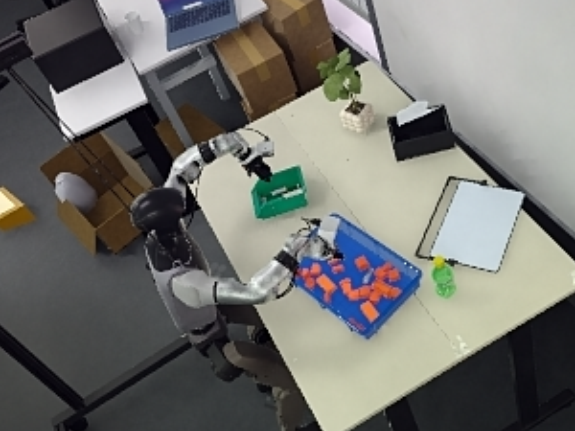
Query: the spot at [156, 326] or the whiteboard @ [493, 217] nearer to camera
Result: whiteboard @ [493, 217]
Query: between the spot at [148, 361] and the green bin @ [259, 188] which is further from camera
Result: spot at [148, 361]
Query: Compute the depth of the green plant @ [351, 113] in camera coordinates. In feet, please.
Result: 8.2
